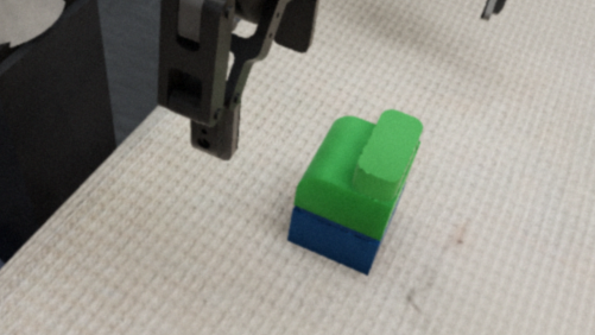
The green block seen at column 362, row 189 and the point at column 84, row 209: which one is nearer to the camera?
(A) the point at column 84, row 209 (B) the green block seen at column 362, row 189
B
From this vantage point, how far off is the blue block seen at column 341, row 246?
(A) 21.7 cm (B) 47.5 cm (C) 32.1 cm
B
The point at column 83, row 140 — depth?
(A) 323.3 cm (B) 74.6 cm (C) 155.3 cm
B
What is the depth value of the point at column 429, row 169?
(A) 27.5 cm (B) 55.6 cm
B
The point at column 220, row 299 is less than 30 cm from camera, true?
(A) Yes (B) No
B
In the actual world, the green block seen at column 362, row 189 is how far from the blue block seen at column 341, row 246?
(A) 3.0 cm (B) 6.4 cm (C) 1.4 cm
B
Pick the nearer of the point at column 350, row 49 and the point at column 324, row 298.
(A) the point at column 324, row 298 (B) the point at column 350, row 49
A
